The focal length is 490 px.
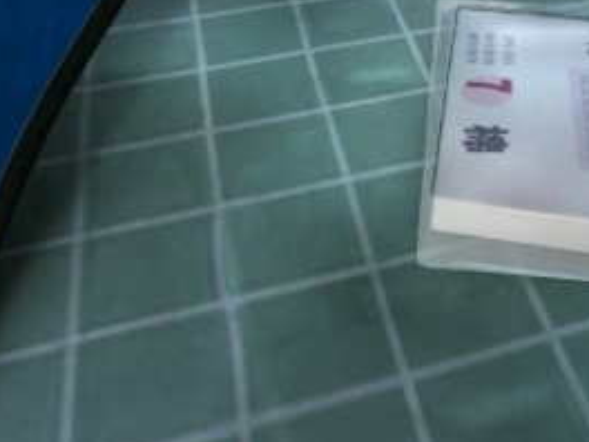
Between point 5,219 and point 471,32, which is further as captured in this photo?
point 471,32

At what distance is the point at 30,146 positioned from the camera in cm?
17.2

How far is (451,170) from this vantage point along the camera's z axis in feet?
0.49

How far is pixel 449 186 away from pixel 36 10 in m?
0.16

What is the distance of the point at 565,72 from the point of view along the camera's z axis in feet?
0.55

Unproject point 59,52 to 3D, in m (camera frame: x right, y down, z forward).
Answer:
(-0.074, -0.056, 0.189)

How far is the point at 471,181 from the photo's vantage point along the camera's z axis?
0.481ft

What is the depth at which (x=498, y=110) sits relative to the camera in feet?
0.53

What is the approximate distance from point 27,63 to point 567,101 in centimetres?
18.7

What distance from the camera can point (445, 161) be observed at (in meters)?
0.15

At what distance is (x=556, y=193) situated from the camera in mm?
139

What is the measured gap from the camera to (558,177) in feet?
0.46

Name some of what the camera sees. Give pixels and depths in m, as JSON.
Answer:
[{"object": "white rectangular box", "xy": [541, 141], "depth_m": 0.151}]

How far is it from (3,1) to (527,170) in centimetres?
19.8

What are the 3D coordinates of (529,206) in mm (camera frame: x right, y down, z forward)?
(73, -5, 138)
